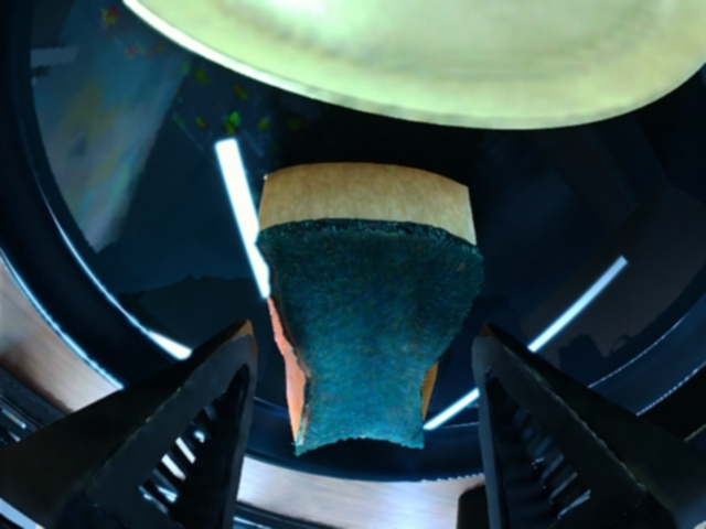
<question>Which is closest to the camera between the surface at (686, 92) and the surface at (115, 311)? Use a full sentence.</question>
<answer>The surface at (686, 92) and the surface at (115, 311) differ in depth, and the closer of them is the surface at (686, 92).</answer>
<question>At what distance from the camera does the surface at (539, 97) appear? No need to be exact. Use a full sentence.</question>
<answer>Along the camera's viewing axis, the surface at (539, 97) is 0.07 meters out.</answer>
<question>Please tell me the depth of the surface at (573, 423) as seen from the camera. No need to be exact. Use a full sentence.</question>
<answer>The surface at (573, 423) lies at roughly 0.05 meters from the camera.</answer>
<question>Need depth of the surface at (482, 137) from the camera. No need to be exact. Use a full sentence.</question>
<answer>The estimated depth of the surface at (482, 137) from the camera is 0.09 meters.</answer>
